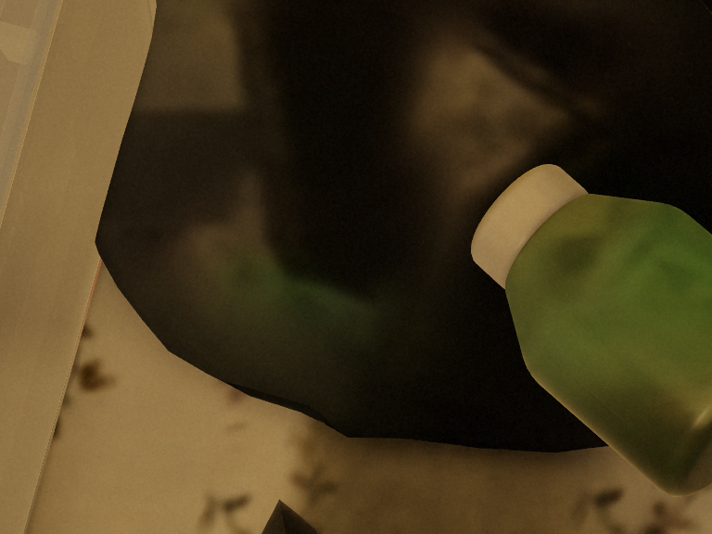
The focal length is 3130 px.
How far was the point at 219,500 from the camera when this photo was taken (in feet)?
2.782

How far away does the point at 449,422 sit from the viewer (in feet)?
2.662

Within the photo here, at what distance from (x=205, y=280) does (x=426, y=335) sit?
0.059 m

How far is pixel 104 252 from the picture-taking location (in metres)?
0.822

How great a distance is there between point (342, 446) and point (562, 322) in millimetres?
147

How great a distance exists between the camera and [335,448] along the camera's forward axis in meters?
0.841

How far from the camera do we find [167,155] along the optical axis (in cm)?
82.2

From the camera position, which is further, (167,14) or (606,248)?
(167,14)

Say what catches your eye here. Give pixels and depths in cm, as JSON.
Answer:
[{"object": "green bottle", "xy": [665, 288], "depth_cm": 70.1}]

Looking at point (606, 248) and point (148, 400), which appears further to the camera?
point (148, 400)

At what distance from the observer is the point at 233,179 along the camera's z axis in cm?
82.0

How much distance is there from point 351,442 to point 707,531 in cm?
9.7

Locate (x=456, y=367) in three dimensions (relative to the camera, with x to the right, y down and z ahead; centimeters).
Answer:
(2.6, 2.6, 81.0)

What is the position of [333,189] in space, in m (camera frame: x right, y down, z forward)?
(-0.006, -0.020, 0.816)

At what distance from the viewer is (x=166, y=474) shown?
85.3cm

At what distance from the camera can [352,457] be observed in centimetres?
83.9

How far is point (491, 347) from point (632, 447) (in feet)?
0.357
